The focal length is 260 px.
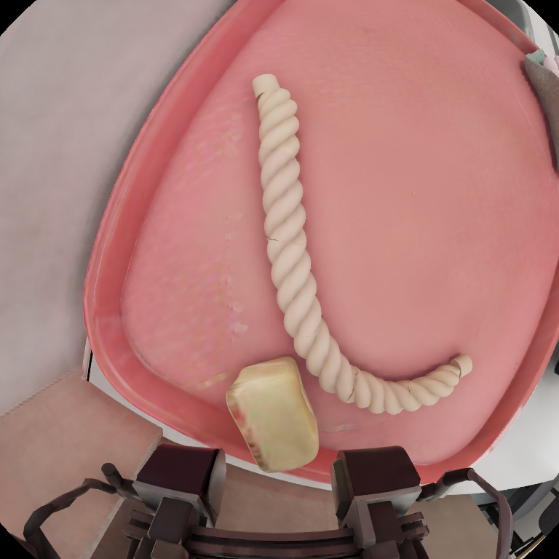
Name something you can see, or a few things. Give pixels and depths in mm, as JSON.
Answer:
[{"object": "cream twisted rope", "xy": [290, 253], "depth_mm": 99}, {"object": "yellow sponge", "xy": [273, 436], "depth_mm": 97}]

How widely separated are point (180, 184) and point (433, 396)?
0.169 m

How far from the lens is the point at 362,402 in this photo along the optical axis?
103 mm

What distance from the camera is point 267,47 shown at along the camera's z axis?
0.104 metres

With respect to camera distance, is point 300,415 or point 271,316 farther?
point 271,316

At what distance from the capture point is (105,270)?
0.360ft

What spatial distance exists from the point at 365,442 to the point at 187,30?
0.262 m

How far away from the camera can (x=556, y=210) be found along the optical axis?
0.109 m

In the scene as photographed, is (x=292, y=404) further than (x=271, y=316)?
No

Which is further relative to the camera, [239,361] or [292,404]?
[239,361]

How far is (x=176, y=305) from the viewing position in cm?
12.3

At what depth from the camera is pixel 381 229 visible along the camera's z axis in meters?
0.116

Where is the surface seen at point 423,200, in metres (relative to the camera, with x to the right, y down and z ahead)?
(0.075, -0.041, 0.113)

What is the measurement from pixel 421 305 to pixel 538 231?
4.65 inches

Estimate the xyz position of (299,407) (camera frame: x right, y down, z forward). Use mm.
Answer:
(8, 54, 98)

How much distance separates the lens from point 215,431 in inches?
4.65

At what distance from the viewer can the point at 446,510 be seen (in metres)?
0.149

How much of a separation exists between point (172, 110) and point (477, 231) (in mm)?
176
